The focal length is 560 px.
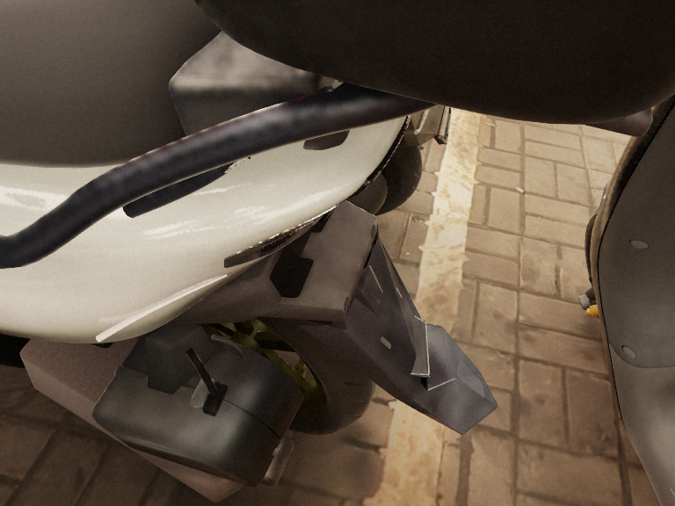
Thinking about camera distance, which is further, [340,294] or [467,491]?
[467,491]

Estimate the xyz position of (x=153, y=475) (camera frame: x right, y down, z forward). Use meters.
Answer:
(-0.310, 0.376, 0.952)

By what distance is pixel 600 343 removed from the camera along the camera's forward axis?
1.263 meters

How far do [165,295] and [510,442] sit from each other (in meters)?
0.813

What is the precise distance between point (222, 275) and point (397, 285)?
298mm

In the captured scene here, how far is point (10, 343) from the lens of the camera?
33.95 inches

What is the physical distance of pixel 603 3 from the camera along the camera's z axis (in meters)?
0.204

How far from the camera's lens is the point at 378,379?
2.260ft

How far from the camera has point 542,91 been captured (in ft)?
0.816

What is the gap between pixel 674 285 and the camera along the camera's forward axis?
0.702m

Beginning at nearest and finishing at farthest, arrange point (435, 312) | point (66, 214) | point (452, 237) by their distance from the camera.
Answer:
point (66, 214) < point (435, 312) < point (452, 237)

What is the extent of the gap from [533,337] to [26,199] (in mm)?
1082

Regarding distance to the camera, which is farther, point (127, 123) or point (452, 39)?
point (127, 123)

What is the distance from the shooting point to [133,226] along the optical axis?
0.423 m

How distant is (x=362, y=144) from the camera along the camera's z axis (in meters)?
0.426

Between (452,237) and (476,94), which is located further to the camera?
(452,237)

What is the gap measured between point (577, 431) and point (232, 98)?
0.997 m

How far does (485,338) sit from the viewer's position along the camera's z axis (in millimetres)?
1239

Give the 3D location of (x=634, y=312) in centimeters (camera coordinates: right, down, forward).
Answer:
(39.8, 7.9, 75.6)

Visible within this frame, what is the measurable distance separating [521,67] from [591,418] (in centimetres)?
106.2

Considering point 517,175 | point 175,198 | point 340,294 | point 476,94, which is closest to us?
point 476,94

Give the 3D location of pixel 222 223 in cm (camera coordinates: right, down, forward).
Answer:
(-8.4, -2.1, 41.2)

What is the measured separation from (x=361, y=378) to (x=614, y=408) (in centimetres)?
65.3
